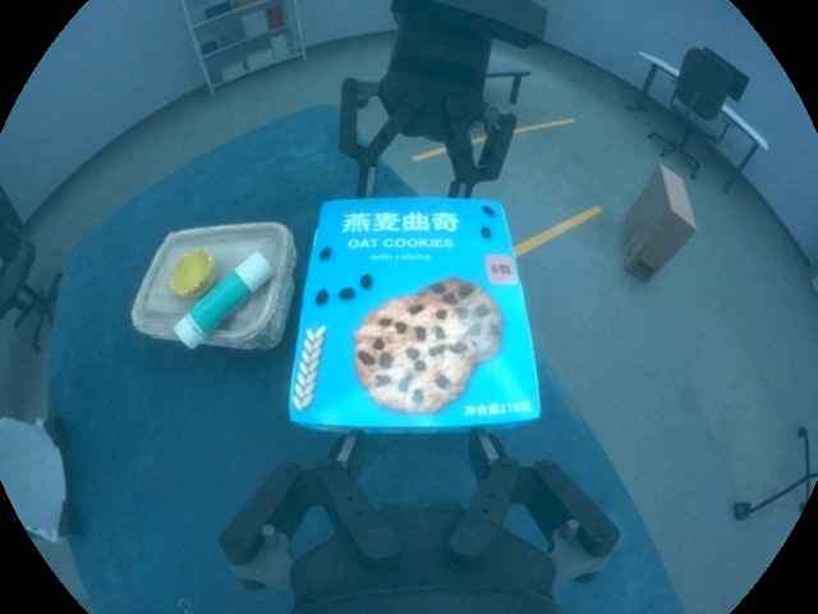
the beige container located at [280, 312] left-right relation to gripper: left
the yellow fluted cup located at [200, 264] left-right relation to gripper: left
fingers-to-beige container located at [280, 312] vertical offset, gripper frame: up: 66 mm
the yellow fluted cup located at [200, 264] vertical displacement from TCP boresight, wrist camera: up: 111 mm
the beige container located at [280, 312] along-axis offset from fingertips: 84 mm
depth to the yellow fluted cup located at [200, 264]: 227 mm
